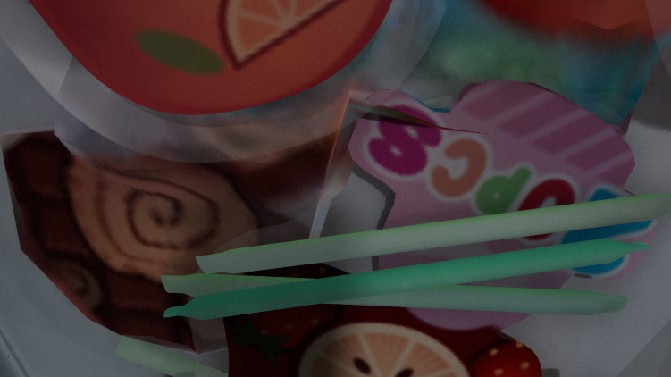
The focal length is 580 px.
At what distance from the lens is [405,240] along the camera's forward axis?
0.299 ft

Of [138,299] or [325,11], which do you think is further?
[138,299]

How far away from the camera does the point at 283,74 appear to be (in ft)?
0.250

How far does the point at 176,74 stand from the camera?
79 millimetres

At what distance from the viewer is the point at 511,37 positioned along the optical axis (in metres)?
0.073

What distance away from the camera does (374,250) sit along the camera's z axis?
9.2 cm

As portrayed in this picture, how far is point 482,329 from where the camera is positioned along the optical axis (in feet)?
0.332

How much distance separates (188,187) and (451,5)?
4.9 cm

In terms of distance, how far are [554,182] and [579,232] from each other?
1.0 centimetres

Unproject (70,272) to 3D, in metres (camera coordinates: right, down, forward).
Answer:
(-0.048, 0.015, 0.108)

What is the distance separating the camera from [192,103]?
0.259ft

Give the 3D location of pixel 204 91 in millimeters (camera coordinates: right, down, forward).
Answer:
(-17, -13, 78)

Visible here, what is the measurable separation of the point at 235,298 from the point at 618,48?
6.7 centimetres

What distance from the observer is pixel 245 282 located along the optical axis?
99mm

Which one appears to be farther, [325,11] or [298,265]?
[298,265]

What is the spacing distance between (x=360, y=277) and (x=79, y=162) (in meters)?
0.049
